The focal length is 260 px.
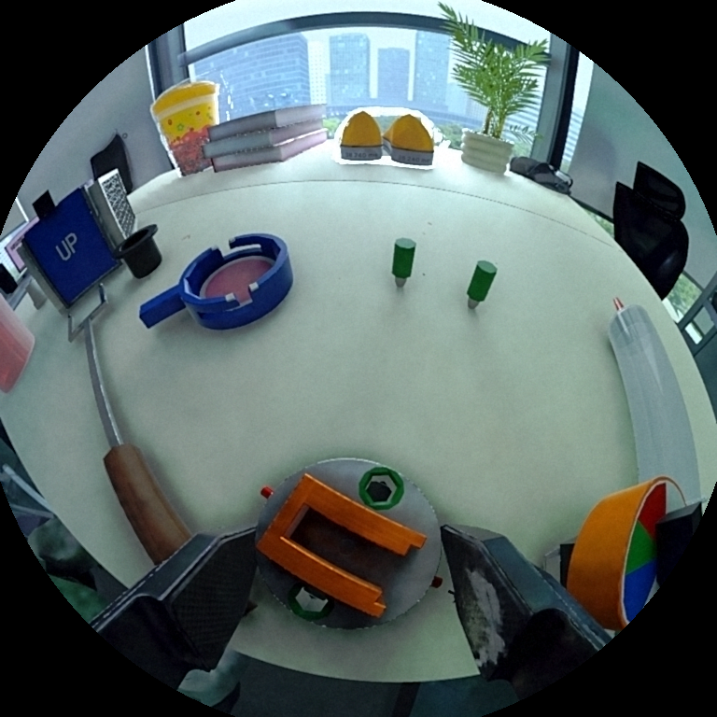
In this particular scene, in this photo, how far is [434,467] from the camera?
0.090 metres

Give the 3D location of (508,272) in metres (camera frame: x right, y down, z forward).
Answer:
(0.109, -0.063, 0.162)

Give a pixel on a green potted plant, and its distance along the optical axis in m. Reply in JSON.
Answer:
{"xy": [484, 151], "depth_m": 0.325}

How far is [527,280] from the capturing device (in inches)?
6.20

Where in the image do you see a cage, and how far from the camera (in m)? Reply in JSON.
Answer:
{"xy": [85, 258], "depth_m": 0.142}

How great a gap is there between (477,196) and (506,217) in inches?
2.33

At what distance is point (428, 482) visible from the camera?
8.7 cm

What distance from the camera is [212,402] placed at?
4.12 inches

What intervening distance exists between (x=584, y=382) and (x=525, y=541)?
0.310ft

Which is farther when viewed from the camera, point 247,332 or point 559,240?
point 559,240

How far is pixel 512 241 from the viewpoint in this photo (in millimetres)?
191

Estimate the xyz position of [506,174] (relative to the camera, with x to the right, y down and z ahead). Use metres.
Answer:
(0.299, -0.372, 0.374)

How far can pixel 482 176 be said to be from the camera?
1.068 feet

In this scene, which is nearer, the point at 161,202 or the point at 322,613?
the point at 322,613

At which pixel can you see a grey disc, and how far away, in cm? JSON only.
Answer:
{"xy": [346, 560], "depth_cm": 5.9}

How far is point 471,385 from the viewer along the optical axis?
110 mm

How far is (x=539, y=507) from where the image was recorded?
0.250 ft

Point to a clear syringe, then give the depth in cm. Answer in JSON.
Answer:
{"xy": [652, 367], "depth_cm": 7.7}

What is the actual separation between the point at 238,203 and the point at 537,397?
0.330 meters

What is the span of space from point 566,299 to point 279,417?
205 mm

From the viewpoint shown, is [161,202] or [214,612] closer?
[214,612]

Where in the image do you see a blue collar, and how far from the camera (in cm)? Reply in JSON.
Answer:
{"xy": [261, 303], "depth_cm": 12.7}
